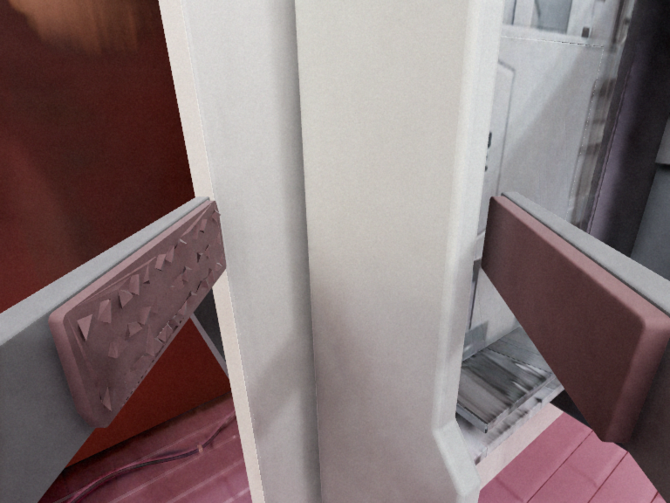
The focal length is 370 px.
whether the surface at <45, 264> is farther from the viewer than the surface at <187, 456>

No.

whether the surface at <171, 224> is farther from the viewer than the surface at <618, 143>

No.

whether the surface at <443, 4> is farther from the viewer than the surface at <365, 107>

No.

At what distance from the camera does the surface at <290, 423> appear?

16.7 centimeters.

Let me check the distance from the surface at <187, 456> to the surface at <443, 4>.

102.0 centimeters.

